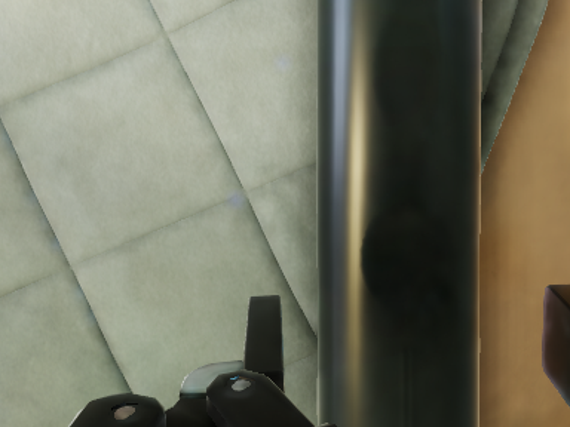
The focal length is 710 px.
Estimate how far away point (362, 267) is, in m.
0.180
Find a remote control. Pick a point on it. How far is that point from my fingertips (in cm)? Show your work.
Where the fingertips would meet: at (408, 325), depth: about 17.0 cm
Remote control: at (373, 361), depth: about 18.1 cm
Ahead = object depth - fingertip depth = 18.1 - 17.0 = 1.1 cm
Right of the fingertips: about -0.7 cm
Down from the fingertips: about 1.1 cm
Distance = sqrt(ahead^2 + right^2 + down^2) = sqrt(1.1^2 + (-0.7)^2 + 1.1^2) = 1.7 cm
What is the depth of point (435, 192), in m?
0.176
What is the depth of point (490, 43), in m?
0.196
